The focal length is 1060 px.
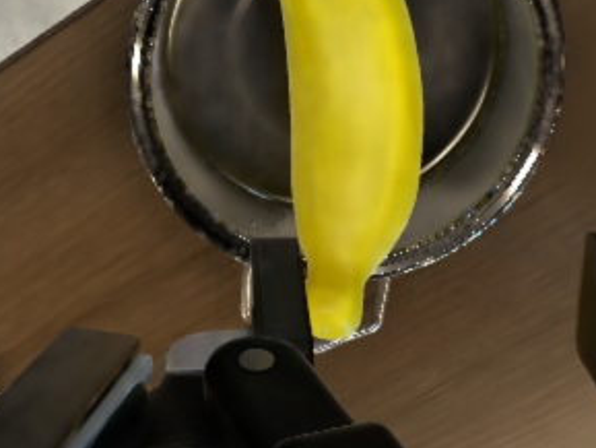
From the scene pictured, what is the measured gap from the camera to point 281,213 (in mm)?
278

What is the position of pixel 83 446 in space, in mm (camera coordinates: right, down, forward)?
(-21, 22, 106)

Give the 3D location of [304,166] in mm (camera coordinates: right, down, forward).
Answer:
(1, -13, 243)

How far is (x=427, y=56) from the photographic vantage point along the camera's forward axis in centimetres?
26.9

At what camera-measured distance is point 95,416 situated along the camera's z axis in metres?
0.109

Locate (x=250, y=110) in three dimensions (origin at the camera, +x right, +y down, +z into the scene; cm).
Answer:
(-1.2, -2.9, 27.1)

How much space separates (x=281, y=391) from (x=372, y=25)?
134 mm

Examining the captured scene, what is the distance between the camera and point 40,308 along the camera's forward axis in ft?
0.953

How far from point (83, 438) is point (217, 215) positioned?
149mm

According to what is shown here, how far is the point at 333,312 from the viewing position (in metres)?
0.232

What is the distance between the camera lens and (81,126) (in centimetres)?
27.1

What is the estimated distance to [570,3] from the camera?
26.8 cm

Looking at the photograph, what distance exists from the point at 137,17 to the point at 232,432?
137mm

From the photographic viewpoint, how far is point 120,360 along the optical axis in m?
0.115

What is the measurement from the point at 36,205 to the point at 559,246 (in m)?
0.142

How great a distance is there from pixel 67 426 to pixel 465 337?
0.212 metres

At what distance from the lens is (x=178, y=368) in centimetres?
13.3
